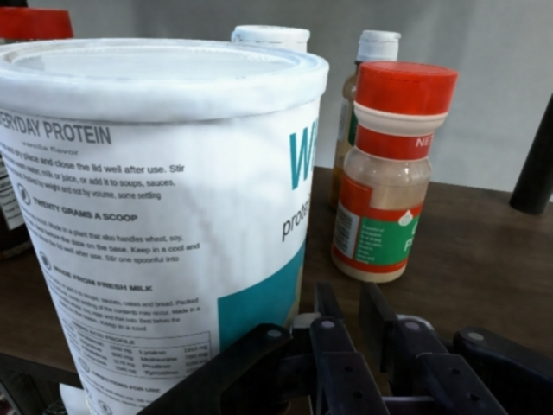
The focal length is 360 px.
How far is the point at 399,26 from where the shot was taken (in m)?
0.420

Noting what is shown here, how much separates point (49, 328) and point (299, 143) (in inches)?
7.00

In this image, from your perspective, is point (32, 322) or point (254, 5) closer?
point (32, 322)

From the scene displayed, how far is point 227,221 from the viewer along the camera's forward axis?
93 mm

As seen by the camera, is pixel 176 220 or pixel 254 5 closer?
pixel 176 220

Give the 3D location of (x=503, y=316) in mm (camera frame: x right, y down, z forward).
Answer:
(136, 66, 214)

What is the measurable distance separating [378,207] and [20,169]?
0.171 m

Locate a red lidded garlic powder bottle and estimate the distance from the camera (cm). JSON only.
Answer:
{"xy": [376, 240], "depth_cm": 21.7}

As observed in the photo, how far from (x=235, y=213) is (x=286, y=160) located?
0.067 ft

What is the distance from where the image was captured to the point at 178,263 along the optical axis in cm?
9.4

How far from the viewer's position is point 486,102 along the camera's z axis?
17.01 inches

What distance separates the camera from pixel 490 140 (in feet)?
1.474

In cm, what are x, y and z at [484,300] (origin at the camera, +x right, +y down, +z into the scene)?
(13.2, 5.9, 22.6)

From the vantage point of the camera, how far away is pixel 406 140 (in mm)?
190

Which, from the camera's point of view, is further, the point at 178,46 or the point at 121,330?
the point at 178,46

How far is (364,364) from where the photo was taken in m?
0.092

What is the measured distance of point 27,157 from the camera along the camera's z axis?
0.084m

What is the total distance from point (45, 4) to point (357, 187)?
0.567 meters
